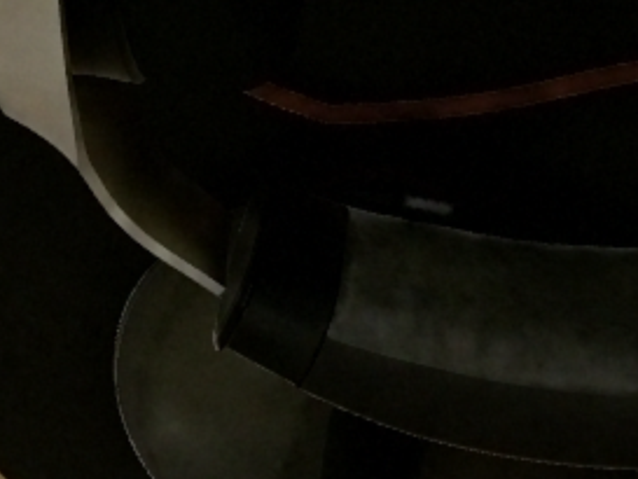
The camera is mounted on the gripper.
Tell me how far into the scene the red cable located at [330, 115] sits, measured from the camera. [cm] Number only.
24.9
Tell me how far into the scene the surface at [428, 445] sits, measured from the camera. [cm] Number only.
26.8
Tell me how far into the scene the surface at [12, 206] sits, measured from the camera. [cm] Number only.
28.7
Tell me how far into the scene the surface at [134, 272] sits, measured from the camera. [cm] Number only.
29.1
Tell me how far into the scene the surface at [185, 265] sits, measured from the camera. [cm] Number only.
20.3
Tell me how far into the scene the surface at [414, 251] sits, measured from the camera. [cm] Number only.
21.7
